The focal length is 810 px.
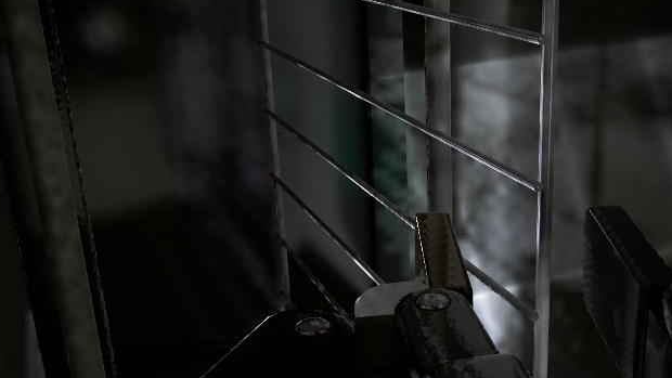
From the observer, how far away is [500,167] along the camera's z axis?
0.536 feet

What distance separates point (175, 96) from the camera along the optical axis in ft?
1.060

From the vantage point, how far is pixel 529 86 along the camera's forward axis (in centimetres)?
23.1

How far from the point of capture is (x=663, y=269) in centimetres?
13.3

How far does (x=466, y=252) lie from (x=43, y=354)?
0.179 metres

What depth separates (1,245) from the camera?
237mm

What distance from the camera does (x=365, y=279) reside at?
38.3cm

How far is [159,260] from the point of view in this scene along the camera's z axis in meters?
0.342

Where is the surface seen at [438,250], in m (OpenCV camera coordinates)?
(0.018, 0.011, 0.145)

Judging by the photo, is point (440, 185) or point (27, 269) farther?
point (27, 269)

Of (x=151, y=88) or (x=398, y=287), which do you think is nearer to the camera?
(x=398, y=287)

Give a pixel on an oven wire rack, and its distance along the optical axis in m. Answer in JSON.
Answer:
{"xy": [547, 87], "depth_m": 0.147}

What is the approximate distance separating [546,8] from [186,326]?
0.254m

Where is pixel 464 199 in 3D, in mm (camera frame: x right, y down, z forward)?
(45, 4, 282)

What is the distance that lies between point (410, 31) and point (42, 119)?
11.4 centimetres

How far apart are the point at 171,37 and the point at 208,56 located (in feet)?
0.054

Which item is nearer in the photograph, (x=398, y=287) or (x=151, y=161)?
(x=398, y=287)

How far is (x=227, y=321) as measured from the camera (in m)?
0.362
